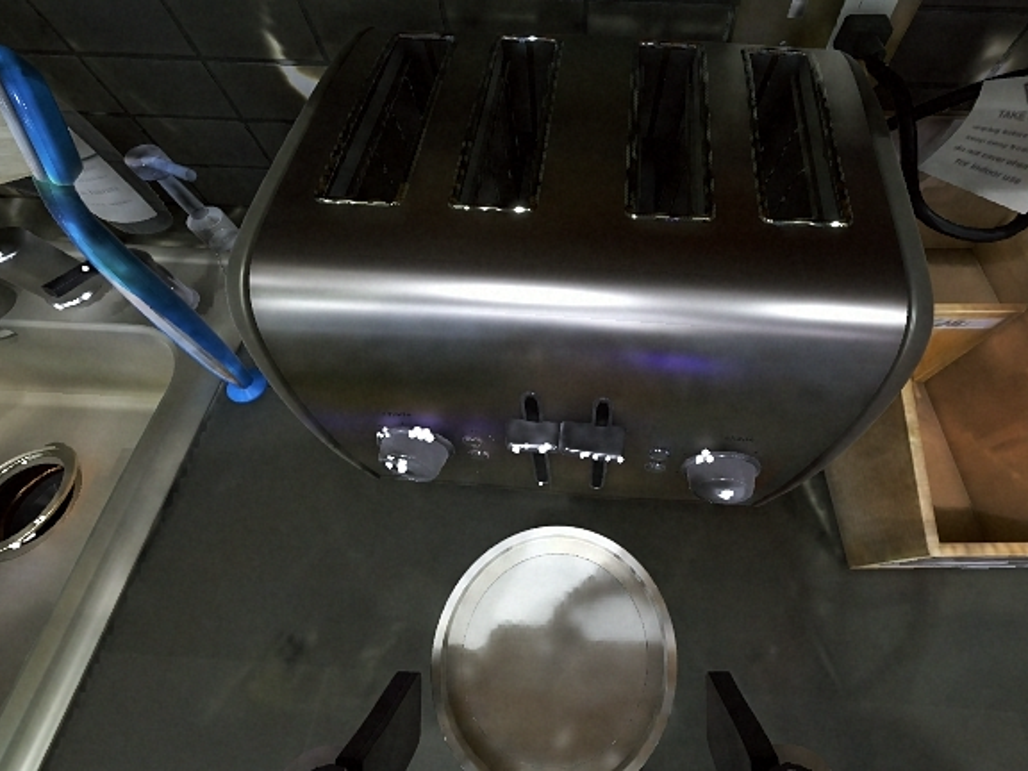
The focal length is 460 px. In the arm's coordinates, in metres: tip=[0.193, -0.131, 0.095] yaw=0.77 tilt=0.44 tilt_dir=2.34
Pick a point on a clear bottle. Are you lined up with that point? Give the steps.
Clear bottle: at (202, 222)
Going straight down, the gripper lands at: (574, 649)
Gap right in the picture ≈ -0.226 m
Gap up in the picture ≈ 0.230 m
Picture right, in the arm's axes = (cos(yaw), sin(yaw)) = (cos(0.77), sin(0.77)) = (0.718, 0.696)
Picture up, in the arm's axes = (-sin(yaw), cos(yaw)) = (-0.696, 0.718)
Move = gap right × picture right + gap up × picture up = -0.226 × (0.718, 0.696) + 0.230 × (-0.696, 0.718) = (-0.322, 0.008) m
Target = tip + move = (0.193, -0.131) + (-0.322, 0.008) = (-0.129, -0.123) m
Length of the move = √((-0.322)² + 0.008²) = 0.322 m
Lined up (within 0.02 m)? 0.322 ≥ 0.02, so no
